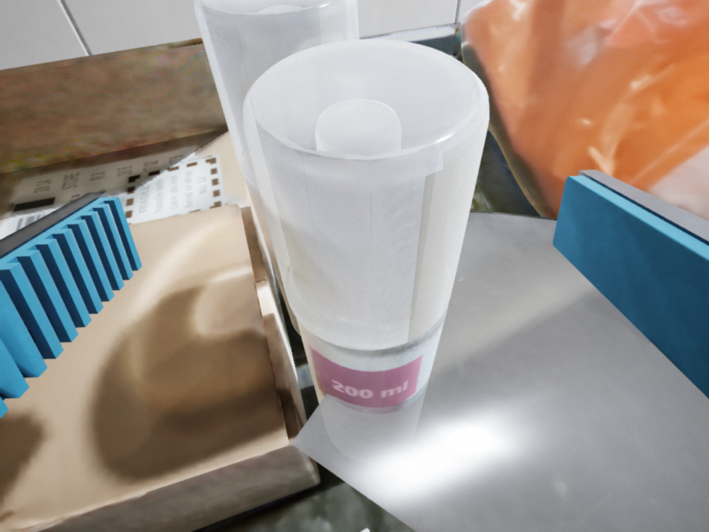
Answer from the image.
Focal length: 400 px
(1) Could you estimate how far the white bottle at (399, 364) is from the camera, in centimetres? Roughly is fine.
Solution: That's 12 cm.
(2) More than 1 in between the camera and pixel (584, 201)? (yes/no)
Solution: yes
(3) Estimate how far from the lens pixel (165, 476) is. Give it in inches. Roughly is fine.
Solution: About 5 in from the camera.
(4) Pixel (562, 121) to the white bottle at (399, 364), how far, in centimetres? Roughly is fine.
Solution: Roughly 25 cm in a straight line.
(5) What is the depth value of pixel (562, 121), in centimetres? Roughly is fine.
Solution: Close to 29 cm.
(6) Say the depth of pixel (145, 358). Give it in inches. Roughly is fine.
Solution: About 5 in.
